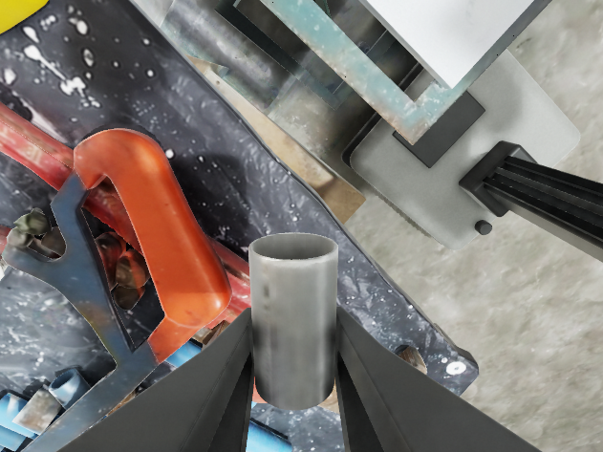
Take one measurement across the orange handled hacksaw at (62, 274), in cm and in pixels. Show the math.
Physical size ≈ 12.7 cm
Endpoints: (15, 221), (149, 373)
Apparent size = sqrt((149 - 15)^2 + (373 - 221)^2) = 203 px
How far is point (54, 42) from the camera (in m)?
0.181
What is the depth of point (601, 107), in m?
1.050
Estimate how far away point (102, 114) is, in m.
0.195
